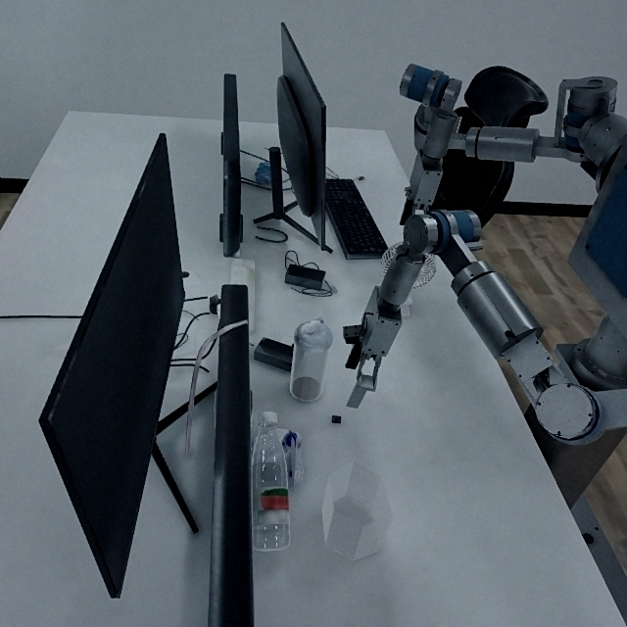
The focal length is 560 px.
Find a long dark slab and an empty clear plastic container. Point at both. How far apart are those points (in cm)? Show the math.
Long dark slab: at (228, 607), depth ≈ 58.6 cm
Empty clear plastic container: at (356, 529), depth ≈ 85.3 cm
Gap in the image plane ≈ 15.5 cm
Depth gap = 85.3 − 58.6 = 26.7 cm
Total distance = √(gap in the image plane² + depth gap²) = √(15.5² + 26.7²) = 30.9 cm
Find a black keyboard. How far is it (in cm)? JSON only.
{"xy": [356, 236], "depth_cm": 163.0}
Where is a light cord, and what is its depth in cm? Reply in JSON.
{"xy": [198, 362], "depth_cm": 91.0}
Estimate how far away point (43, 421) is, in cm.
49.2
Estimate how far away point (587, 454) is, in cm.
115.3
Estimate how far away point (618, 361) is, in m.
1.018
